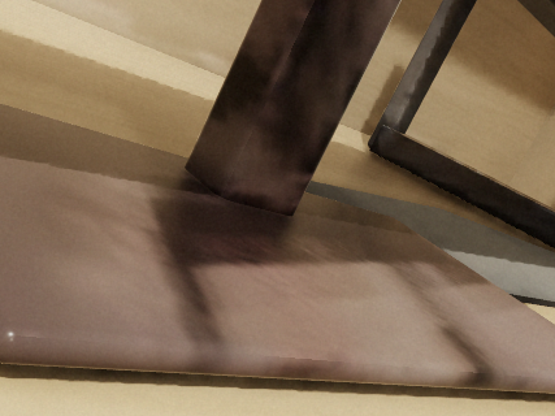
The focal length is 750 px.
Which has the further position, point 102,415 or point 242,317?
point 242,317

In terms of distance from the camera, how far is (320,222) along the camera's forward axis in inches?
11.58

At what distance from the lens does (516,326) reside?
0.282 m

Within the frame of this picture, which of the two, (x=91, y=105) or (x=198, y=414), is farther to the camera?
(x=91, y=105)

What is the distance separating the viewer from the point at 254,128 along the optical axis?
0.253 meters

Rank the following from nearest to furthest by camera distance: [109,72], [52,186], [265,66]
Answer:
1. [52,186]
2. [265,66]
3. [109,72]

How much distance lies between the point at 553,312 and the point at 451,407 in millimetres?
220

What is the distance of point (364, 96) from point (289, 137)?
65.5 cm

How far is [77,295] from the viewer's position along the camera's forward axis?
137 millimetres

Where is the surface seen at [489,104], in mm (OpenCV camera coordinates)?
(287, -141, 1043)

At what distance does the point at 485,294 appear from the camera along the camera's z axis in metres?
0.312

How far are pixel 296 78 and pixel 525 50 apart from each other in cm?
86.4

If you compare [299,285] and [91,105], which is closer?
[299,285]

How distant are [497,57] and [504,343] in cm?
82.2

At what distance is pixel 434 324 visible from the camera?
23.3 centimetres

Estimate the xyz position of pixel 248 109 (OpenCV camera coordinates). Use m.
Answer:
(-0.010, -0.033, 0.254)

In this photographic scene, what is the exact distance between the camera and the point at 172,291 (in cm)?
16.0

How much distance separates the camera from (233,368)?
0.149 metres

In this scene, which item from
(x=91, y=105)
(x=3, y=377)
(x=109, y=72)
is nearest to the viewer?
(x=3, y=377)

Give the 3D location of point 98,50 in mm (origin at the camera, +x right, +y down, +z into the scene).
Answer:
(-128, -112, 526)

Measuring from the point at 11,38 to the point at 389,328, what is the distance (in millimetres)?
295

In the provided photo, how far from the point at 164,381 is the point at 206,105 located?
38.9cm

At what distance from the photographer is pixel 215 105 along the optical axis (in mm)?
268
